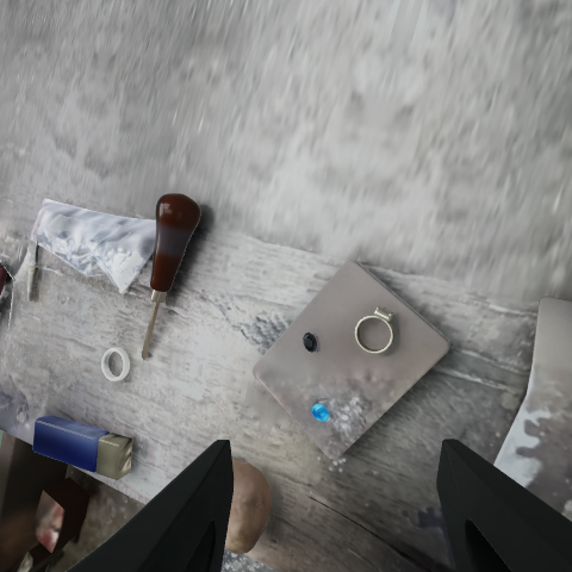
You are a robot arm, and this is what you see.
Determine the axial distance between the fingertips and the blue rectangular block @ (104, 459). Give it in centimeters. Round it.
around 11 centimeters
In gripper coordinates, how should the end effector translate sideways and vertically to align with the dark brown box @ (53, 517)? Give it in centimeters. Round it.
26 centimeters left, 27 centimeters down
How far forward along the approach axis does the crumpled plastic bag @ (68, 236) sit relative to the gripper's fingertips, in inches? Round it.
around 7 inches
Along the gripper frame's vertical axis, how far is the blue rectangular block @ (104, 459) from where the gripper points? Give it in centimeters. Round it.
11 centimeters down
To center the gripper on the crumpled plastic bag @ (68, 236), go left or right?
left
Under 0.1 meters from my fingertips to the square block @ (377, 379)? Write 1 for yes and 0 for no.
1
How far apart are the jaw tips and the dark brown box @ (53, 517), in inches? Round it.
around 16 inches
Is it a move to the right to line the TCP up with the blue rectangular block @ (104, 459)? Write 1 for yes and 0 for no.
0
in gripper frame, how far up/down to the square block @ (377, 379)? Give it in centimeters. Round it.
3 centimeters down
